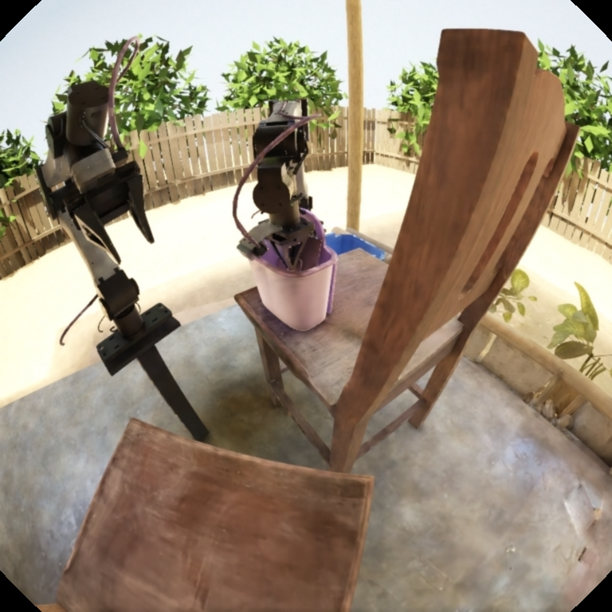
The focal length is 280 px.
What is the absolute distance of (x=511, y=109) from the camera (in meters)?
0.10

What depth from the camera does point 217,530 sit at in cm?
28.0

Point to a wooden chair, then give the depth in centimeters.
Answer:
(466,255), 18.8 centimeters

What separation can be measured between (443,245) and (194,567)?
0.46 meters

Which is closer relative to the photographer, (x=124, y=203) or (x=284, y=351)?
(x=124, y=203)

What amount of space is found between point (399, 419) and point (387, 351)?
22.86 inches

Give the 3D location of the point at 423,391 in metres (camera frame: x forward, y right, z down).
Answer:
(0.783, 0.364, 0.265)

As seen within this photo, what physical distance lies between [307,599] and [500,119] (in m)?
0.49

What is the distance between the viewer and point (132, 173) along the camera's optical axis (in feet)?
0.87

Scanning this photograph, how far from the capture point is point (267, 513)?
30.5 cm

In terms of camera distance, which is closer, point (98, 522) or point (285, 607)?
point (285, 607)

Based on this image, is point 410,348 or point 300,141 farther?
point 300,141

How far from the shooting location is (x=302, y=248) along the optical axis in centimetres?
54.2

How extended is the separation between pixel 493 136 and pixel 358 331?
1.628ft

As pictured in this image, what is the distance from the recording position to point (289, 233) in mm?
464

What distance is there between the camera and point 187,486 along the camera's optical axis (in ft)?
1.08

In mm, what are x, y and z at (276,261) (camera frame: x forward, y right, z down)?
(631, -67, -101)

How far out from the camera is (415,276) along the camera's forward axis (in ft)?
0.68
